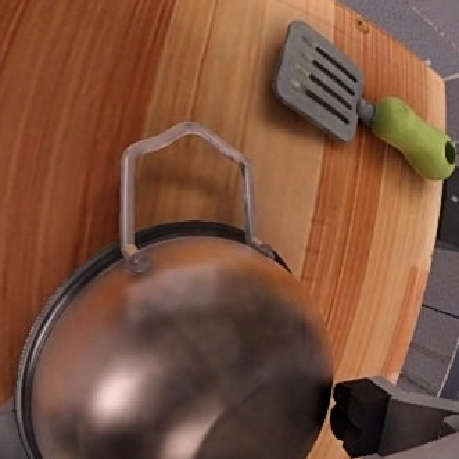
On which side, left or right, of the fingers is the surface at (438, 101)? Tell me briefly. The surface at (438, 101) lies to the gripper's right.
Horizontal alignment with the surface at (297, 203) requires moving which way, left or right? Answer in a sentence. With respect to the fingers, the surface at (297, 203) is located on the right.
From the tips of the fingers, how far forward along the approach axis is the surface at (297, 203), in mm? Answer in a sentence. Moving straight along its axis, the tool tip reaches the level of the surface at (297, 203) after 19 millimeters.
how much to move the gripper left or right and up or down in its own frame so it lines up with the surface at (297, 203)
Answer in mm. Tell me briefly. Shift 32 millimeters to the right and 62 millimeters up.
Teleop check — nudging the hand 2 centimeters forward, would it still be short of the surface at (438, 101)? Yes.
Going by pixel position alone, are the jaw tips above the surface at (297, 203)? No.
